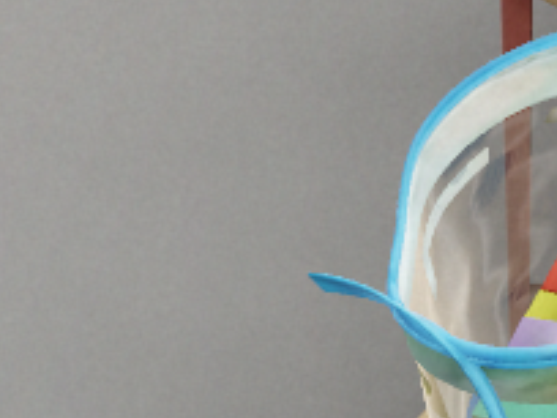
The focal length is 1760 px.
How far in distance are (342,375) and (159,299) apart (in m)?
0.30

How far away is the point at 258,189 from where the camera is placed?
8.212 ft

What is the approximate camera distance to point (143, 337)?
2335mm

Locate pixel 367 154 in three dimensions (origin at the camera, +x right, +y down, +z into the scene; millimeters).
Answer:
(125, -77, 2516)

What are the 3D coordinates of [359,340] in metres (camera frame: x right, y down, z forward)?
(0.103, 0.168, 2.266)

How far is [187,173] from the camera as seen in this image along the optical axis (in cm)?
255.5

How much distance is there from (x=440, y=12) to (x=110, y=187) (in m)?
0.58

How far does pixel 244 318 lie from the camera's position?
2328 millimetres

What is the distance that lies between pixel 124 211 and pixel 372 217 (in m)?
0.36

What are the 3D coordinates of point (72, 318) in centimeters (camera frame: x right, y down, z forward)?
(-28.1, 14.9, 238.4)

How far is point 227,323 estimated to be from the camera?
232.6 cm

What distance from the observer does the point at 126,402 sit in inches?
88.83

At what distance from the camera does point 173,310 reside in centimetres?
236.2

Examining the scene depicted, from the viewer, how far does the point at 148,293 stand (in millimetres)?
2392

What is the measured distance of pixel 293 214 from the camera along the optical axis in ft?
8.05
